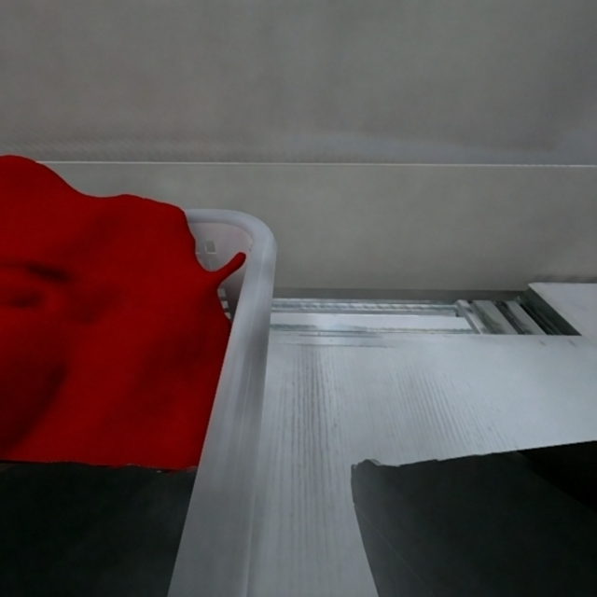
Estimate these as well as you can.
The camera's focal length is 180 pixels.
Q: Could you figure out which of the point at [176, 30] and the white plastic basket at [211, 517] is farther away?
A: the point at [176, 30]
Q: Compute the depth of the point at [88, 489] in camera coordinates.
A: 2.6 cm
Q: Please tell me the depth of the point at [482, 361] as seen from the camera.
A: 16.7 cm
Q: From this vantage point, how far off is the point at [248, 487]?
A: 3.9 cm
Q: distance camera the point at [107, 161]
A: 16.3 cm
